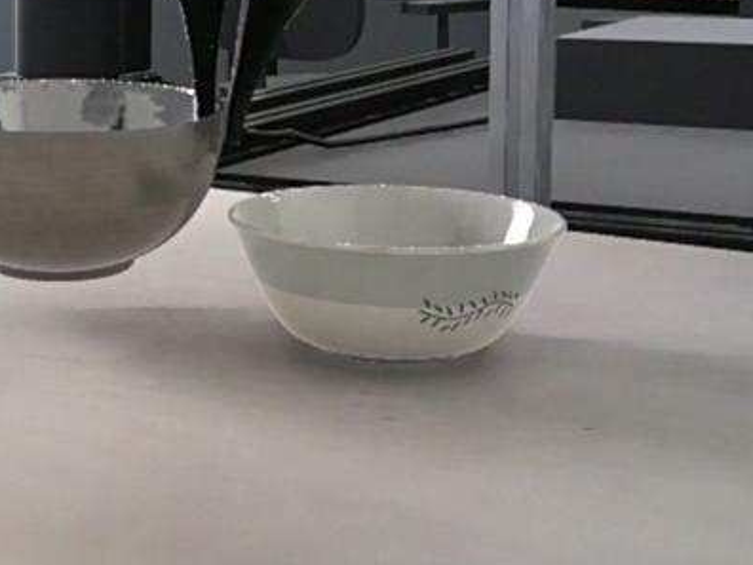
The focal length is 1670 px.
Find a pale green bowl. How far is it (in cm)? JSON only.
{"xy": [390, 240], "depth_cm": 71.8}
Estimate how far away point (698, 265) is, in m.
0.82
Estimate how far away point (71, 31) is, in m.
1.08
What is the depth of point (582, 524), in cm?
48.0
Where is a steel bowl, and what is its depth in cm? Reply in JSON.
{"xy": [57, 175], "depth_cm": 64.4}
